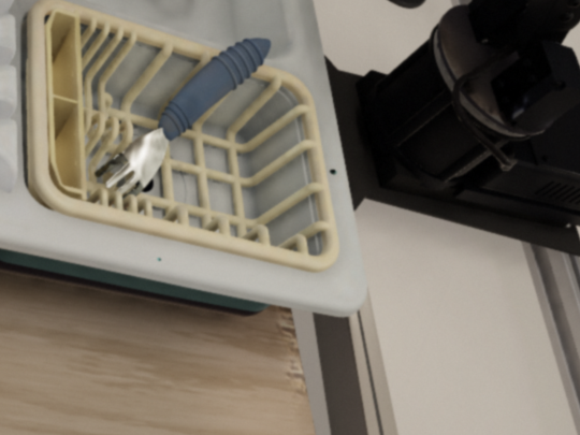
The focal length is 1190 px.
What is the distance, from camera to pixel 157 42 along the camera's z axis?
659 millimetres

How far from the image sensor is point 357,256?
0.680 m

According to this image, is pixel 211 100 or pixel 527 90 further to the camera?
pixel 527 90

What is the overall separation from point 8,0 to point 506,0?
333mm

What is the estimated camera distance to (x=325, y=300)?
0.648 meters

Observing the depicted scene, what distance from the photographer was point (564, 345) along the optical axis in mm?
899

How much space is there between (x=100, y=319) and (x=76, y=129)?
11.9 cm

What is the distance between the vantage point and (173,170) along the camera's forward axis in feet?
2.297

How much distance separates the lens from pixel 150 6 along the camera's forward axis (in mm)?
765

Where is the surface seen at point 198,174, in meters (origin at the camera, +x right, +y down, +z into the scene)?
(-0.055, -0.026, 0.703)

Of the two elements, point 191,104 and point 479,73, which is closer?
point 191,104

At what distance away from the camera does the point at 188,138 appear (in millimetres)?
714

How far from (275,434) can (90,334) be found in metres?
0.127

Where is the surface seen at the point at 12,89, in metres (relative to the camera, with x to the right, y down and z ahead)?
(-0.133, -0.061, 0.562)

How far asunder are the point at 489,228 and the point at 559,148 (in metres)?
0.074

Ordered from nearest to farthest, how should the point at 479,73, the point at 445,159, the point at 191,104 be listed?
the point at 191,104, the point at 479,73, the point at 445,159

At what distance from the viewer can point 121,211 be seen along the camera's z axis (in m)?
0.582
